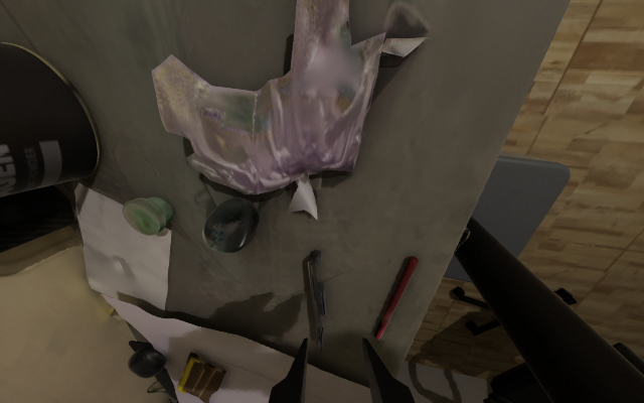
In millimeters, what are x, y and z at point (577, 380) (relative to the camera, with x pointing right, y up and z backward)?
(393, -275, -301)

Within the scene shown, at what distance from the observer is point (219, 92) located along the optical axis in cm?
13.3

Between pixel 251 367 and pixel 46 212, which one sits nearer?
pixel 46 212

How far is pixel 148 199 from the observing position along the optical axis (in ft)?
0.677

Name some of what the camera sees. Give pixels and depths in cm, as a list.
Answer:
- brown grooved slab [202,373]: 36.7 cm
- dark oval shell [223,238]: 17.8 cm
- red pen [401,286]: 20.4 cm

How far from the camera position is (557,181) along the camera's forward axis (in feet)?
2.191

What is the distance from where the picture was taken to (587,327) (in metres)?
0.350

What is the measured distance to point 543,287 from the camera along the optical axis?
1.410 ft

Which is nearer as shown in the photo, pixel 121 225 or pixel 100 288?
pixel 121 225

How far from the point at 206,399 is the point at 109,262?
36.5 centimetres

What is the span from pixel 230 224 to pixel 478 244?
0.696m

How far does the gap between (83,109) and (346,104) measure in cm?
25.5

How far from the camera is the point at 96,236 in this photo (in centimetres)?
27.0

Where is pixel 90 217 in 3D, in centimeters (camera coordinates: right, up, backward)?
(-30.4, -2.0, -25.6)

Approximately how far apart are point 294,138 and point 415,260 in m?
0.158

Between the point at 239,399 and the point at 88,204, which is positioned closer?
the point at 88,204

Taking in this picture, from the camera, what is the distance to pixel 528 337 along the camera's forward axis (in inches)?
14.80

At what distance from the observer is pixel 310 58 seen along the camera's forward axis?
0.122 meters
